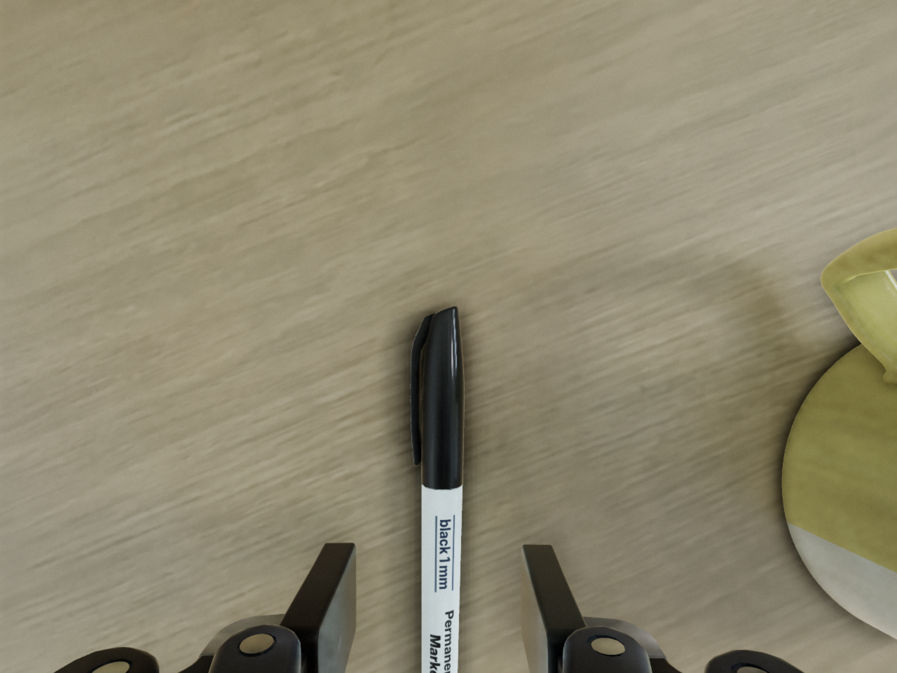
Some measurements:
How far away is the surface at [229, 226] from the hand's fingertips?
approximately 12.2 centimeters
Which gripper-frame move puts the fingers right at the surface at [476, 245]?
1.1 centimeters to the right, then 8.7 centimeters up, then 4.1 centimeters forward
Determine the axial distance between the fingertips and the surface at [392, 547].
approximately 4.2 centimeters
Identify whether the surface at [392, 547] is left or right of the gripper in the image.
left
